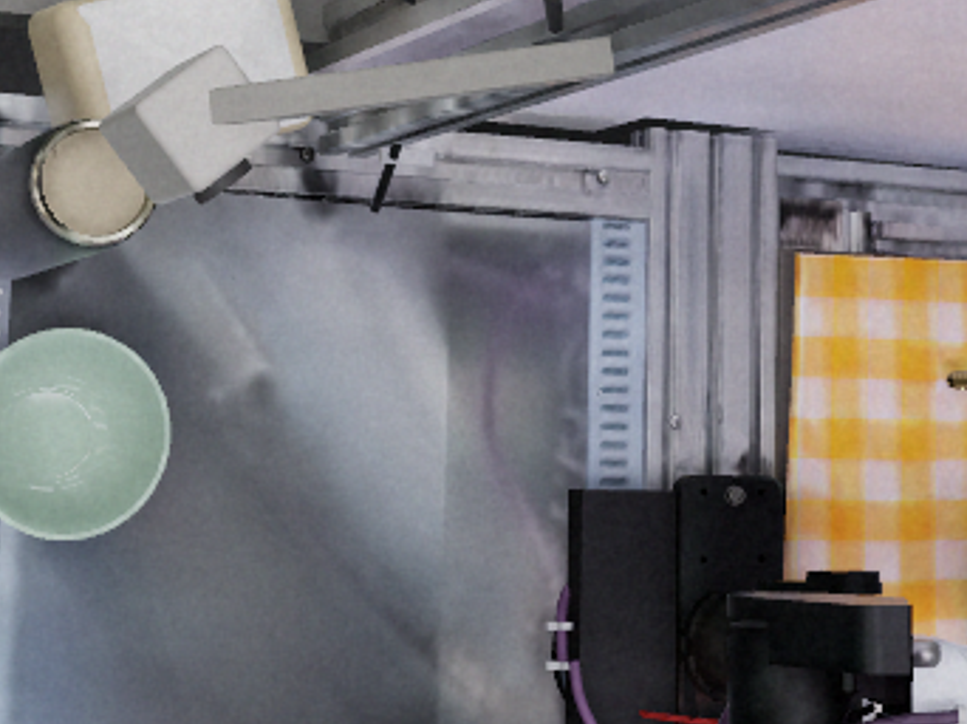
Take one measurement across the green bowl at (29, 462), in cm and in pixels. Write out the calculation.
Actual span ≈ 10.9 cm
Edge pixels: (65, 328), (65, 539)
Span in pixels = 539 − 328 = 211 px
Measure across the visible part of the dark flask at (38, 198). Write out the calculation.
Actual span ≈ 6.3 cm
Edge pixels: (12, 150), (72, 260)
Span in pixels = √((72 − 12)² + (260 − 150)²) = 125 px
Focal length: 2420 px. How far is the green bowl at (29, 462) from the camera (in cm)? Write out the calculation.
Distance = focal length × actual span ÷ span in pixels = 2420 × 10.9 ÷ 211 = 125.0 cm
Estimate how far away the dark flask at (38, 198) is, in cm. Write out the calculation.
Distance = focal length × actual span ÷ span in pixels = 2420 × 6.3 ÷ 125 = 122.0 cm
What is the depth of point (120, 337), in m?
1.332
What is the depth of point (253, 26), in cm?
128.4
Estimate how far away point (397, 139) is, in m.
1.331
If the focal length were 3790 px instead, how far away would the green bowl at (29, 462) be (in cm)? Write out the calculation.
Distance = focal length × actual span ÷ span in pixels = 3790 × 10.9 ÷ 211 = 195.8 cm
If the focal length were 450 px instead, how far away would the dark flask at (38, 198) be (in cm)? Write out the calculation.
Distance = focal length × actual span ÷ span in pixels = 450 × 6.3 ÷ 125 = 22.7 cm
